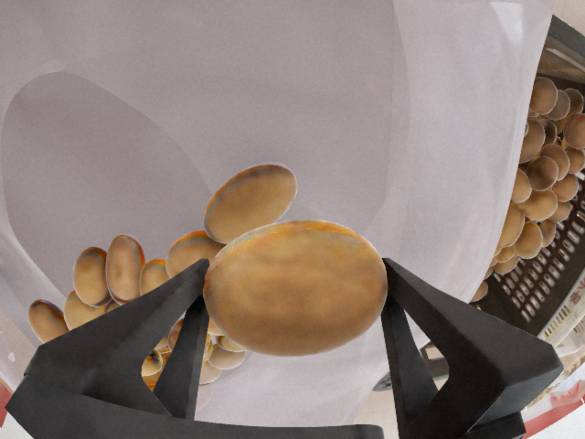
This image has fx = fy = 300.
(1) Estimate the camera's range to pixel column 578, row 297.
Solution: Along the camera's viewing axis, pixel column 578, row 297 is 47.5 centimeters out.
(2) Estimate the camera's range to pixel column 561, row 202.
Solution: Along the camera's viewing axis, pixel column 561, row 202 is 33.1 centimeters out.
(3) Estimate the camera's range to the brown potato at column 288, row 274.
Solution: Along the camera's viewing axis, the brown potato at column 288, row 274 is 8.6 centimeters out.
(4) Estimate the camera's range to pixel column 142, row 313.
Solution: Along the camera's viewing axis, pixel column 142, row 313 is 6.6 centimeters out.
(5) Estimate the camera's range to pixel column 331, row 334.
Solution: Along the camera's viewing axis, pixel column 331, row 334 is 9.0 centimeters out.
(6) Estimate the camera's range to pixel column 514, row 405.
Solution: Along the camera's viewing axis, pixel column 514, row 405 is 4.5 centimeters out.
